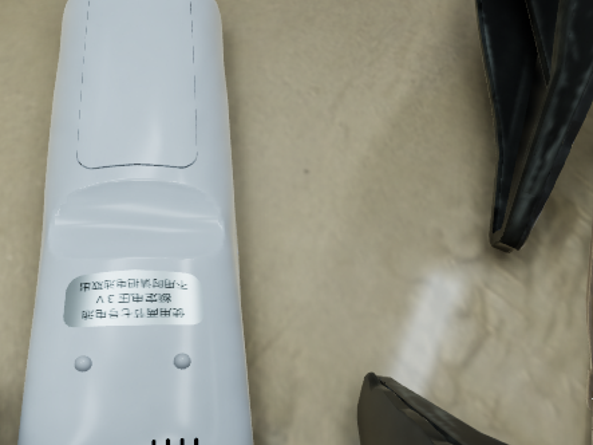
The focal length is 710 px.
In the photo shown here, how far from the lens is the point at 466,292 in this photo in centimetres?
17.4

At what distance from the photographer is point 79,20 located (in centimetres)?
18.3

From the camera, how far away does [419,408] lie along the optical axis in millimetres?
123

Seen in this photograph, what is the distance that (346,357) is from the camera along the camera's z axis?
16.0 centimetres

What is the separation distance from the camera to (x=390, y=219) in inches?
7.22

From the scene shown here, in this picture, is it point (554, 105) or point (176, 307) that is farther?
point (554, 105)

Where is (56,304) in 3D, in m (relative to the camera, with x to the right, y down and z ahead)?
(-0.048, 0.016, 0.137)

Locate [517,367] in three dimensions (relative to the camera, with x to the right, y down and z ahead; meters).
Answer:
(0.049, 0.033, 0.165)

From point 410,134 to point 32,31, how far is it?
0.114 m

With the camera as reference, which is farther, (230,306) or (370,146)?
(370,146)

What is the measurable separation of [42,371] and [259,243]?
6.3 centimetres

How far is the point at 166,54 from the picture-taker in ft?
0.578

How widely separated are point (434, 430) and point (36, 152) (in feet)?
0.407

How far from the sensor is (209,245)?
0.497ft

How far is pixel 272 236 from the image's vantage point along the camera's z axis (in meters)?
0.176

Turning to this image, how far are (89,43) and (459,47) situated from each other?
11.2cm

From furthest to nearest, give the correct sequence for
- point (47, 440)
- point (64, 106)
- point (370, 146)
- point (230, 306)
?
point (370, 146)
point (64, 106)
point (230, 306)
point (47, 440)
